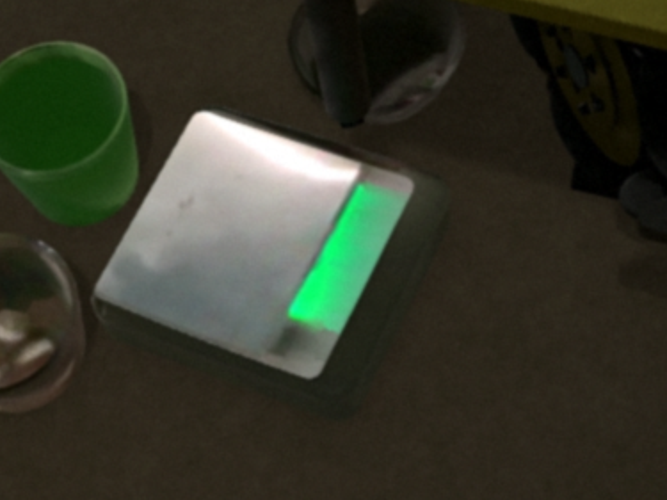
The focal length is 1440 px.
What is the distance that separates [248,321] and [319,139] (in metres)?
0.114

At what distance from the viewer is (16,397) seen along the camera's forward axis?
71.2 cm

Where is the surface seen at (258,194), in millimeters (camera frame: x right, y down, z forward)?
(-38, -28, 728)

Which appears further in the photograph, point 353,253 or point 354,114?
point 353,253

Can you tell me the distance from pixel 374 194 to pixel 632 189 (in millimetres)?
124

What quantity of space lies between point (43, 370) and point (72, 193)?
0.329ft

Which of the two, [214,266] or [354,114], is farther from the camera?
[214,266]

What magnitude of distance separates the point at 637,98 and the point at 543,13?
151 mm

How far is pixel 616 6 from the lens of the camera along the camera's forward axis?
0.477m

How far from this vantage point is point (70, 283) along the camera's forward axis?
72.0 cm

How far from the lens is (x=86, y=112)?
0.806 metres

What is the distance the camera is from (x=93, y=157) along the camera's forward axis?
28.38 inches

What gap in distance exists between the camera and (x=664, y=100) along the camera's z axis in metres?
0.613

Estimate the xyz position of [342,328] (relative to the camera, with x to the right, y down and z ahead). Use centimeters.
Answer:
(0.4, 3.8, 69.3)

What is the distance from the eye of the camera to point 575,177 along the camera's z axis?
75.8 centimetres

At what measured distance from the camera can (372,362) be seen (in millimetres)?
713

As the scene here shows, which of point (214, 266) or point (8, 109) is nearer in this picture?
point (214, 266)
